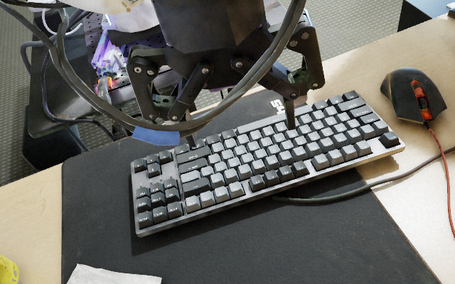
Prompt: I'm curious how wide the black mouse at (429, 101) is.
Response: 72mm

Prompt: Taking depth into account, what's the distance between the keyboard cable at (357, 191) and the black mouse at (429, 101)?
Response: 176mm

